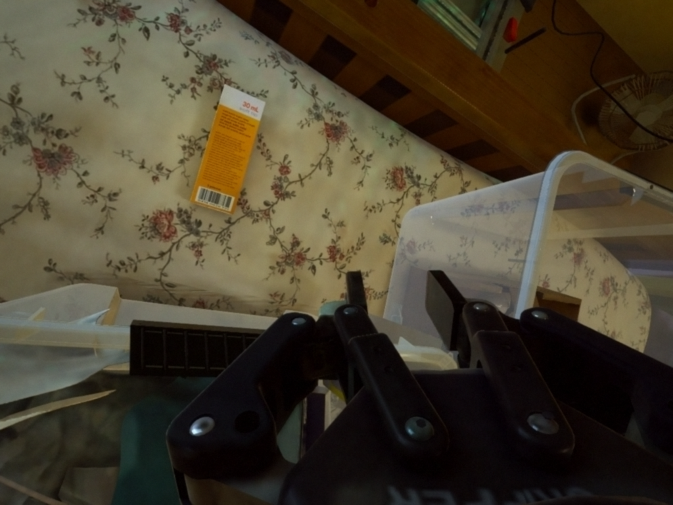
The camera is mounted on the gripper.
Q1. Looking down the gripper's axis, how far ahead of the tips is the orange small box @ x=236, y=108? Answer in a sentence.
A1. In the gripper's forward direction, the gap from the tips to the orange small box @ x=236, y=108 measures 27.4 centimeters.

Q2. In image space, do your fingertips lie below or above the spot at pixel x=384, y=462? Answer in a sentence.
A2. In the image, the fingertips are above the spot at pixel x=384, y=462.

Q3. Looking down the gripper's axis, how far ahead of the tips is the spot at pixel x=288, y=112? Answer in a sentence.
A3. In the gripper's forward direction, the gap from the tips to the spot at pixel x=288, y=112 measures 34.3 centimeters.

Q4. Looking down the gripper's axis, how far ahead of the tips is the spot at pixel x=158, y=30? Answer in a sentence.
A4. In the gripper's forward direction, the gap from the tips to the spot at pixel x=158, y=30 measures 31.2 centimeters.

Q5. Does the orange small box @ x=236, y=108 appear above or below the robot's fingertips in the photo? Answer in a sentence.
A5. The orange small box @ x=236, y=108 appears above the robot's fingertips in the photo.

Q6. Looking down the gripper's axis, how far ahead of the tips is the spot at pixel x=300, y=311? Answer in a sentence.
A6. In the gripper's forward direction, the gap from the tips to the spot at pixel x=300, y=311 measures 30.0 centimeters.

